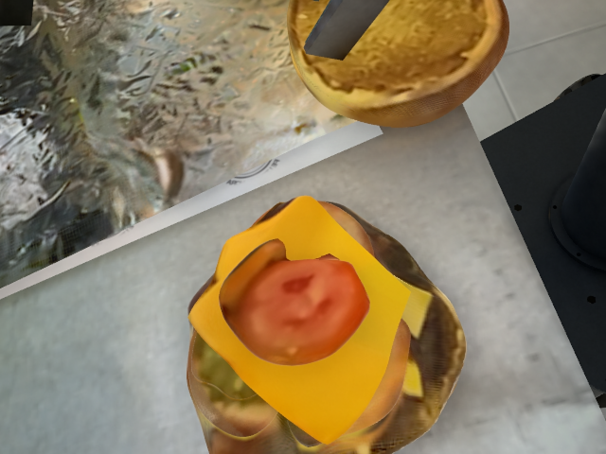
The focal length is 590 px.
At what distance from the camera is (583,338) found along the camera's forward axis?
0.91 meters

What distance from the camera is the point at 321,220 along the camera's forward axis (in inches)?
9.96

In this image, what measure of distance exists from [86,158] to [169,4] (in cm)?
12.5

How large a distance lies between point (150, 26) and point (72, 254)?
0.546 ft

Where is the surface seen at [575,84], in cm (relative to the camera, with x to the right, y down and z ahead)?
(56.0, -29.3, 123.2)

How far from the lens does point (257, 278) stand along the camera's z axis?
0.24 m

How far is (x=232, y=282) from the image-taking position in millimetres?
238

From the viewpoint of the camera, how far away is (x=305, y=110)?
13.43 inches

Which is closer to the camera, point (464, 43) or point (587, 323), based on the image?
point (464, 43)

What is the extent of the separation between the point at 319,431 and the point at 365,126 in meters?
0.18

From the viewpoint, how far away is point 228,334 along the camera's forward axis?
0.24 m

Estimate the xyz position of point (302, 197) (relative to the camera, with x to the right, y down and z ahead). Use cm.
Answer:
(0.0, -1.3, 25.8)

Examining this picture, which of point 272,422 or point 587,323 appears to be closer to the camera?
point 272,422

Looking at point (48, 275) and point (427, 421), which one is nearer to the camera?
point (427, 421)

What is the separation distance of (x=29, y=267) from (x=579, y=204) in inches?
31.12

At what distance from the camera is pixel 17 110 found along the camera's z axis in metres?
0.39

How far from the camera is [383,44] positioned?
12.83 inches

